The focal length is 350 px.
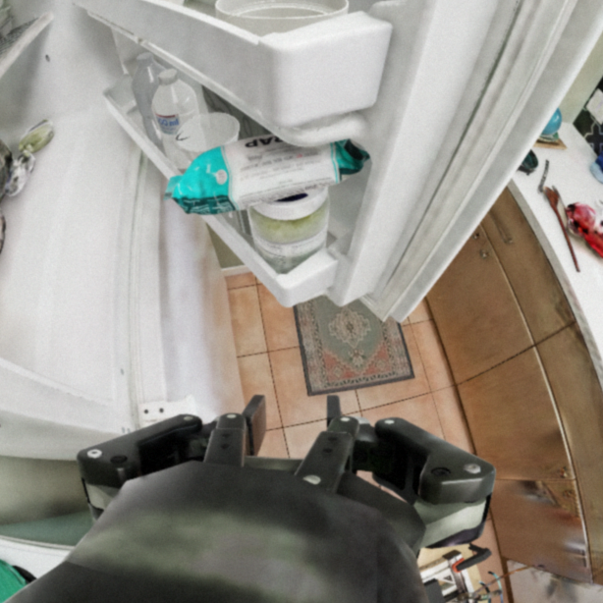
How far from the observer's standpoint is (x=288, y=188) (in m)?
0.26

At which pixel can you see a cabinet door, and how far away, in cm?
[468,320], 128.6 cm

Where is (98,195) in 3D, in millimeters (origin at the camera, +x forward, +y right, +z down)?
(527, -362, -182)

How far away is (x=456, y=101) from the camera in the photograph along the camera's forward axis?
0.18 m

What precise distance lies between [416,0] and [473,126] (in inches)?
3.76

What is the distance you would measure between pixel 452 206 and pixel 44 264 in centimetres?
57.6

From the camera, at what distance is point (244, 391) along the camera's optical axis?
1.50 meters

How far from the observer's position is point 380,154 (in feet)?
0.69

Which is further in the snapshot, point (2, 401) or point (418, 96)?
point (2, 401)

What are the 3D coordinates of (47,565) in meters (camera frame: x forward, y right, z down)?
(0.455, -0.557, 0.564)

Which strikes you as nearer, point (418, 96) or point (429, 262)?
point (418, 96)

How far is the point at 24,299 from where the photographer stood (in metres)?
0.43

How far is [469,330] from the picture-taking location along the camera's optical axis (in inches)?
50.72

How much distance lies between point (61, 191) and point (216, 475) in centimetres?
68.0

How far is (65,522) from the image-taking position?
30.90 inches

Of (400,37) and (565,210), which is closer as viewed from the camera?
(400,37)

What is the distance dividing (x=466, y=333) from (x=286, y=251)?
1207 mm

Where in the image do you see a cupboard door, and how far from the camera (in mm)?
(519, 520), 1000 mm

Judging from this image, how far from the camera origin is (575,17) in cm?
9.5
